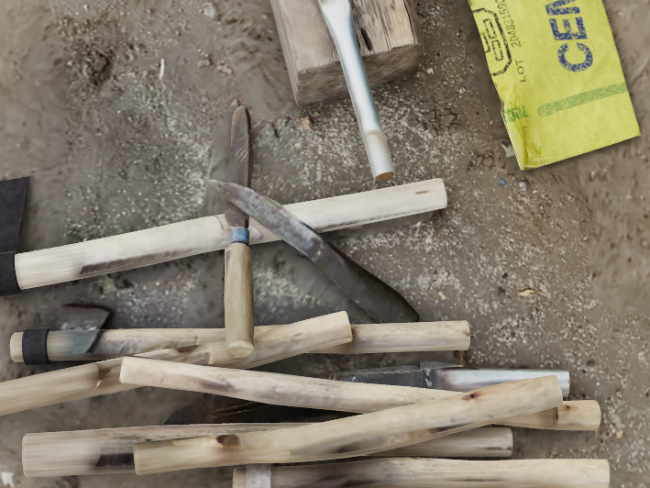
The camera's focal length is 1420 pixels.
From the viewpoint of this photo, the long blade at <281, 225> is 6 feet away.
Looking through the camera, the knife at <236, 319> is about 6 feet away.
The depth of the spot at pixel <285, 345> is 6 feet.
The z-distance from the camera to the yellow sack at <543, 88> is 6 feet.
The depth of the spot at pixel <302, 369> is 6 feet.
